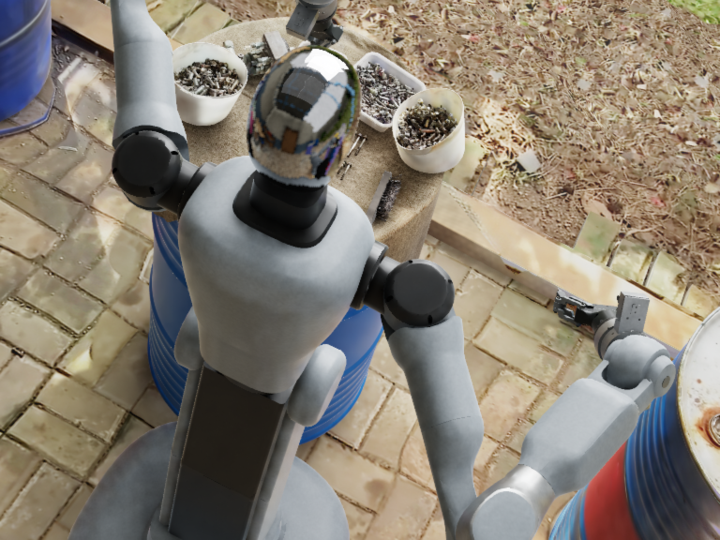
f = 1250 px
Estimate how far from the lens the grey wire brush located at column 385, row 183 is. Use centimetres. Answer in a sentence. The camera is separated from the grey wire brush located at column 385, row 183 by 239 centimeters.
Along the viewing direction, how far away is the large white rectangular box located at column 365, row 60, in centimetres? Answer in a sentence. The depth of the large white rectangular box located at column 365, row 60 is 254 centimeters.
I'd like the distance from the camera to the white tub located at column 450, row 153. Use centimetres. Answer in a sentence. The depth at the white tub located at column 450, row 153 is 240 centimeters.
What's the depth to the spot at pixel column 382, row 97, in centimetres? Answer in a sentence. The spot at pixel column 382, row 97 has a depth from the camera of 250 centimeters.
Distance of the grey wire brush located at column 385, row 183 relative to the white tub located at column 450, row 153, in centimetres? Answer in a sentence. The vector from the white tub located at column 450, row 153 to the grey wire brush located at column 385, row 183 has a length of 14 centimeters.
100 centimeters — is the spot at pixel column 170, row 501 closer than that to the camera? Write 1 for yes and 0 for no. 0
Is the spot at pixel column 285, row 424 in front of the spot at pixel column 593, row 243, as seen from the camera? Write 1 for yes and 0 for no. 1
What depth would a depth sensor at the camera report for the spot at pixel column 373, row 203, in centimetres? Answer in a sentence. By my estimate, the spot at pixel column 373, row 203 is 235 centimeters from the camera.
